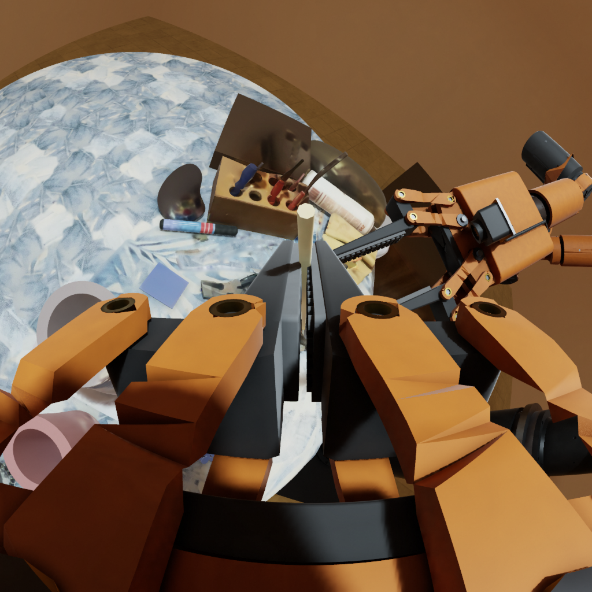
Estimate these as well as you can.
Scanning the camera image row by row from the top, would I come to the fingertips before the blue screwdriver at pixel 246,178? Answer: No.
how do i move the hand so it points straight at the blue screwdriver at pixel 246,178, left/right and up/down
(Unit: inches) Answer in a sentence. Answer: To aim the arm at the blue screwdriver at pixel 246,178, jog it 3.7 inches left and 1.7 inches up.
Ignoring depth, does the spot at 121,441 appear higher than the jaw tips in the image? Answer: No.
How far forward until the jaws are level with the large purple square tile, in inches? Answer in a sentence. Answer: The axial distance from the jaws to the large purple square tile is 11.2 inches.
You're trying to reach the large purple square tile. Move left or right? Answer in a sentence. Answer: Measured against the claw, the large purple square tile lies left.
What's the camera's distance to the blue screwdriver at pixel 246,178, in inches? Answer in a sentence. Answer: The depth of the blue screwdriver at pixel 246,178 is 17.4 inches.
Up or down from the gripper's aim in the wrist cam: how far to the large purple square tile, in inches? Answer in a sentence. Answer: To line the gripper up with the large purple square tile in its own frame, it must move 4.3 inches down.
